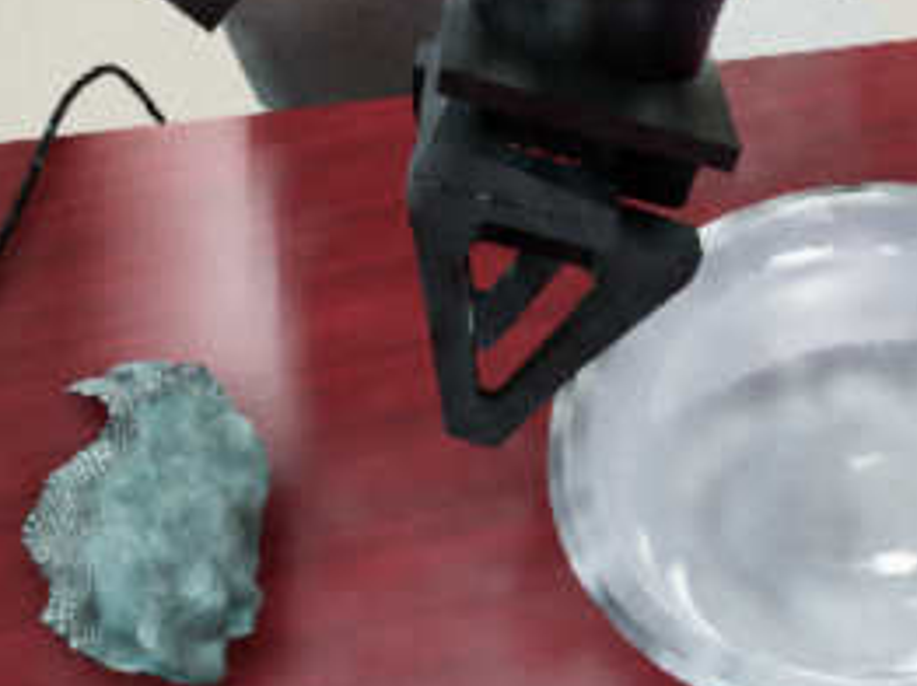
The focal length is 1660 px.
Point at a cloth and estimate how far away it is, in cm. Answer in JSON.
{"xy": [138, 509], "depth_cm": 56.8}
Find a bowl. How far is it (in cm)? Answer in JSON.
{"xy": [558, 418], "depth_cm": 51.0}
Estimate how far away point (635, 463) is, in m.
0.52
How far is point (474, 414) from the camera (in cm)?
40.9
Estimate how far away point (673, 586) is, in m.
0.50
